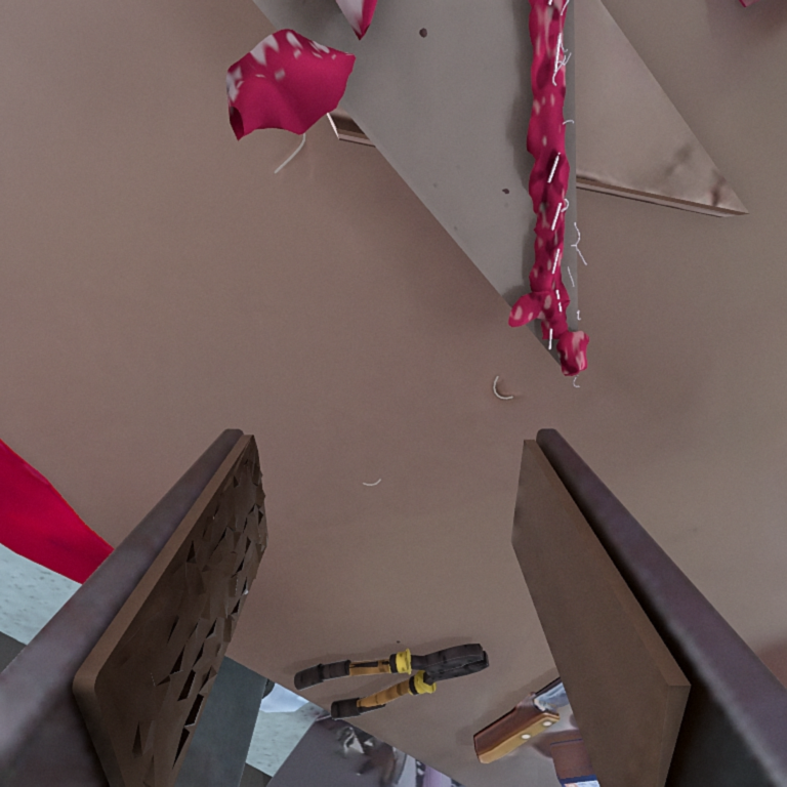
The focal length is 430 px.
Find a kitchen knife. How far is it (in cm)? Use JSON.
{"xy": [552, 698], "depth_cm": 38.4}
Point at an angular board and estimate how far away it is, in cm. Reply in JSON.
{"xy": [443, 73], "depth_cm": 14.1}
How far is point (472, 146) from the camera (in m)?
0.151
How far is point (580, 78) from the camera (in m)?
0.155
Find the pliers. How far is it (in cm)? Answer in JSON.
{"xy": [397, 662], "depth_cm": 35.4}
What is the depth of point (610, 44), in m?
0.150
